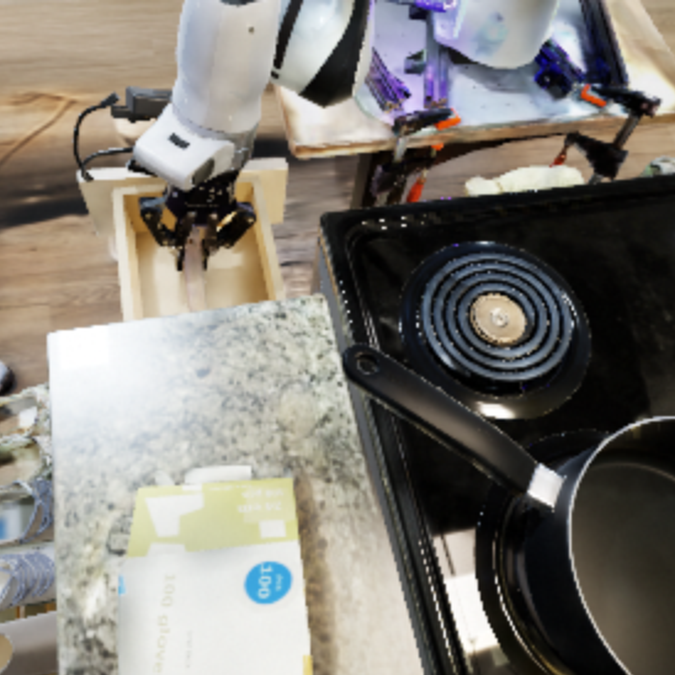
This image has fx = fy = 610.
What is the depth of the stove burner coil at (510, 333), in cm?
58.5
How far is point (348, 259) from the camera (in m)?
0.597
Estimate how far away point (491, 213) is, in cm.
64.6
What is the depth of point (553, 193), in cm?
66.0
